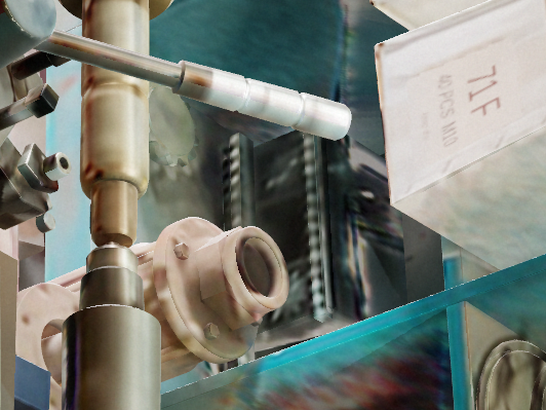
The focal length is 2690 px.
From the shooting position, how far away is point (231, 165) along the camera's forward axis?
285.3 cm

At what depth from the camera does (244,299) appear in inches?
93.57

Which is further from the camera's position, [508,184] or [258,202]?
[258,202]

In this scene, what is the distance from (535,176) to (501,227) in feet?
0.304

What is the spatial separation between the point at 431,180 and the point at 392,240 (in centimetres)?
60.8

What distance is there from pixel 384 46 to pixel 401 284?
55.1 cm

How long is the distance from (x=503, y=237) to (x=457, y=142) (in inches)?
5.02

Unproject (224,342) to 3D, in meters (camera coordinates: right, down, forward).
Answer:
(-0.044, 0.123, 2.409)

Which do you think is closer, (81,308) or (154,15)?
(81,308)

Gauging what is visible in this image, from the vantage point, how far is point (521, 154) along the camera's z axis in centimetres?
222.3

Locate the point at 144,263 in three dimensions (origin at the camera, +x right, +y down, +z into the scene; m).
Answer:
(-0.115, 0.052, 2.407)

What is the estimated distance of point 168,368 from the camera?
2.434 meters

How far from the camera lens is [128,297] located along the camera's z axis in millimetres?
1391

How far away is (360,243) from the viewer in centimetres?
281.5

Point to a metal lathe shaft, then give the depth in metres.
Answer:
(111,116), 1.438 metres

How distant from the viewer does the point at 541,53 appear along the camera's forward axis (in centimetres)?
224.5

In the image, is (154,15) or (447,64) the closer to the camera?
(154,15)

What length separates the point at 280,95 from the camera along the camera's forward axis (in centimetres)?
130.0
